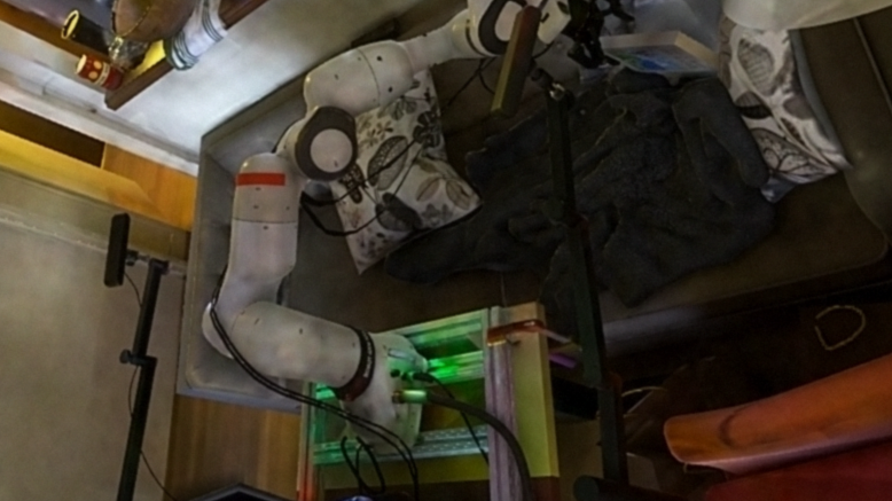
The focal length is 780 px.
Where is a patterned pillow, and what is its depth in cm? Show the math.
Location: (782, 92)
Endpoints: (738, 111), (812, 80)
Size in the image = √((812 − 738)² + (111 − 80)²) = 80 px
Real size ≈ 13.4 cm
Depth = focal length × real size ÷ size in the image = 780 × 13.4 ÷ 80 = 130.7 cm
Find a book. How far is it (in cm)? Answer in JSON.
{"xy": [634, 55], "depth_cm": 152.0}
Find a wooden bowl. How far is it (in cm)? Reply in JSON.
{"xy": [162, 12], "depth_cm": 193.2}
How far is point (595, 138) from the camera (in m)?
1.70
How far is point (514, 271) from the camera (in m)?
1.80
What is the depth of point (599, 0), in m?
1.62
